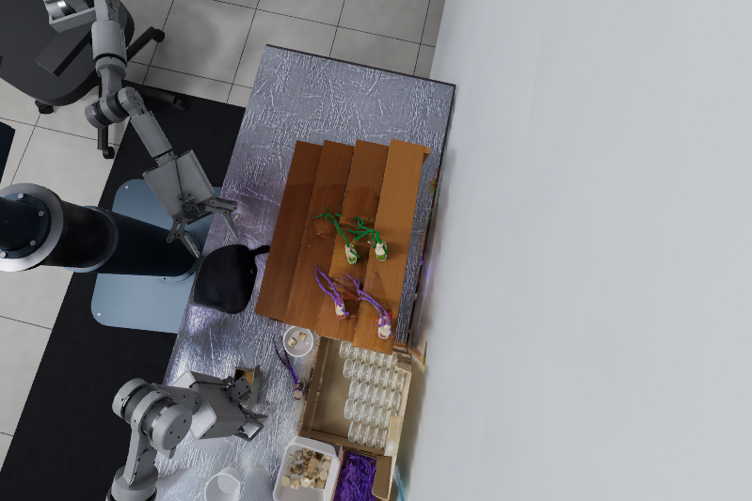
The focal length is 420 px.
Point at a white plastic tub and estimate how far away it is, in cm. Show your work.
Location: (301, 498)
Endpoints: (280, 468), (334, 483)
Apparent span = √((334 - 280)² + (483 - 468)²) = 56 px
Real span ≈ 11.5 cm
Distance = focal length × real span / apparent span = 420 × 11.5 / 56 = 86.2 cm
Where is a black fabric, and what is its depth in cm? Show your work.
Location: (219, 290)
Endpoints: (214, 310), (240, 244)
Apparent span = √((240 - 214)² + (310 - 244)²) = 71 px
Real span ≈ 16.4 cm
Distance = focal length × real span / apparent span = 420 × 16.4 / 71 = 97.0 cm
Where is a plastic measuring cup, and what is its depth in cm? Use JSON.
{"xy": [226, 481], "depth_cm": 93.0}
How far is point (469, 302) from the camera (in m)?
0.638
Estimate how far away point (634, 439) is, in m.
0.260
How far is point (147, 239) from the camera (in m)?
1.128
